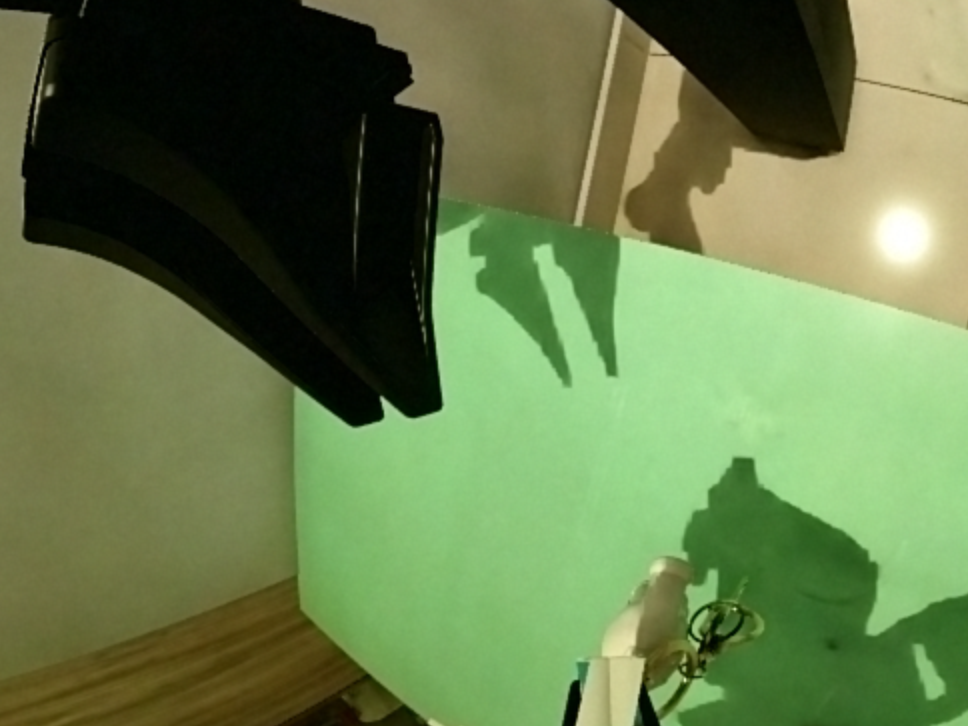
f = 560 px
Shift needed to aim at the spot at pixel (221, 17), excluding any forward motion? No need to be exact.
8 cm left and 13 cm up

Lateral offset direction of the spot at pixel (475, 275) relative to the TCP: left or right?
left

